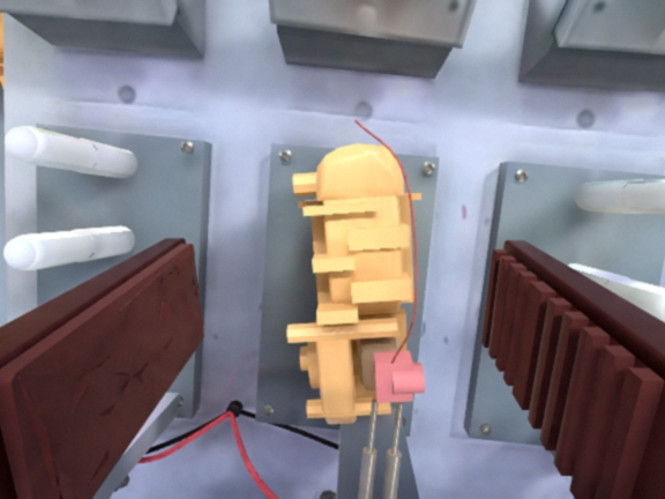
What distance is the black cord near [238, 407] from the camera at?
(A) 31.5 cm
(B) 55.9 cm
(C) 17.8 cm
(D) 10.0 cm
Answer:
C
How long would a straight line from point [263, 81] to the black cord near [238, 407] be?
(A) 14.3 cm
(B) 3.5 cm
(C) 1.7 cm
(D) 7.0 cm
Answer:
A
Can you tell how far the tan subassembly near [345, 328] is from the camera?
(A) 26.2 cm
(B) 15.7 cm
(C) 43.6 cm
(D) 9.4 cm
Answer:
D
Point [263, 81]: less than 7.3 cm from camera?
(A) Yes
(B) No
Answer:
B
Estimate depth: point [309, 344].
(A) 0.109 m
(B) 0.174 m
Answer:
A
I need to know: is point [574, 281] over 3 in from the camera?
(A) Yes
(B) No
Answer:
B
